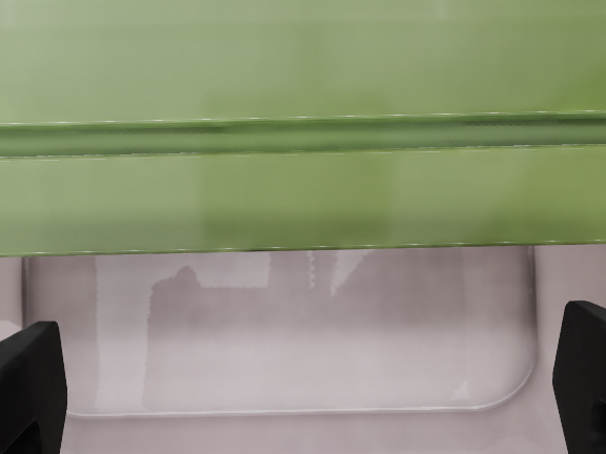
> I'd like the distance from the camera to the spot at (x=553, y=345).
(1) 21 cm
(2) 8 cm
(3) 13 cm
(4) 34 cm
(1) 21 cm
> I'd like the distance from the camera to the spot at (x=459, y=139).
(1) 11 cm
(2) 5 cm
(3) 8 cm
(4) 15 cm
(1) 11 cm
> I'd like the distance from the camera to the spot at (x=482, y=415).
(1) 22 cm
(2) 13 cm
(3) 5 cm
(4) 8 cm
(1) 22 cm
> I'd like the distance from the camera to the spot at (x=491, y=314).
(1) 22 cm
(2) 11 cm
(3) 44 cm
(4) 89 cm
(1) 22 cm
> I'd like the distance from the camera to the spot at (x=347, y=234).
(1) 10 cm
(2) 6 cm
(1) 10 cm
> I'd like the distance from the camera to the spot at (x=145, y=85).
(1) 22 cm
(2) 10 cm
(2) 10 cm
